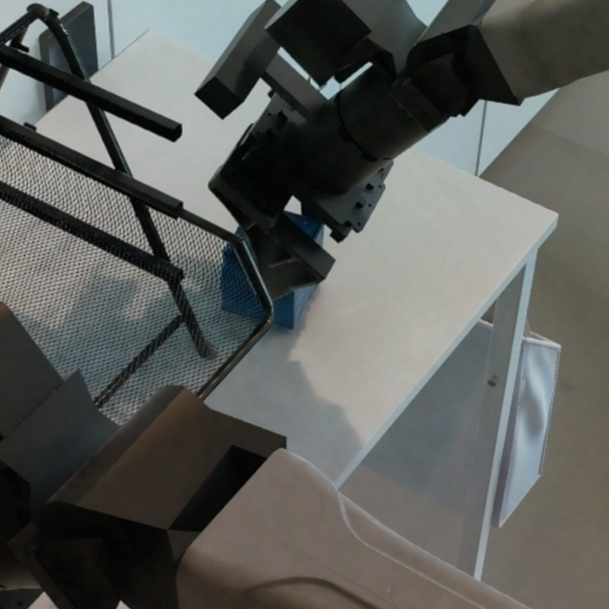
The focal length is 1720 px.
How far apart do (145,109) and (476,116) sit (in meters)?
1.322

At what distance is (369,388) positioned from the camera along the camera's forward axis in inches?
47.65

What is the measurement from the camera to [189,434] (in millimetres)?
621

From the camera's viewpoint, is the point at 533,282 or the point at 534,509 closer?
the point at 534,509

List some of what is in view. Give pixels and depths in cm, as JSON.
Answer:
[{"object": "black mesh rack", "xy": [121, 248], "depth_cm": 114.7}]

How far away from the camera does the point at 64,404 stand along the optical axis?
0.648 m

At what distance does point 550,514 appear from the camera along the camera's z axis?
2.080 meters

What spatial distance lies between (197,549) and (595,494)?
1.577 m

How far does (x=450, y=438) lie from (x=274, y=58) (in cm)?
55.9

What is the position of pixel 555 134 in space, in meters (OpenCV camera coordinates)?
(0.372, -0.252, 2.560)

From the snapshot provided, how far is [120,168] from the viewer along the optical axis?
114.1cm

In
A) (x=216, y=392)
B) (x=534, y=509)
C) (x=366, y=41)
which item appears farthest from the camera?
(x=534, y=509)

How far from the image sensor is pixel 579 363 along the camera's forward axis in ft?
7.379

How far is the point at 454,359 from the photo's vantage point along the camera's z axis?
1508 mm

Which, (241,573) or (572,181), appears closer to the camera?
(241,573)

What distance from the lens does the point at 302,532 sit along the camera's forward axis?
0.586 meters

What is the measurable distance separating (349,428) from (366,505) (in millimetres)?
912

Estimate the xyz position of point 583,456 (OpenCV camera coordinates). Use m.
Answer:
(0.346, 0.188, 2.143)
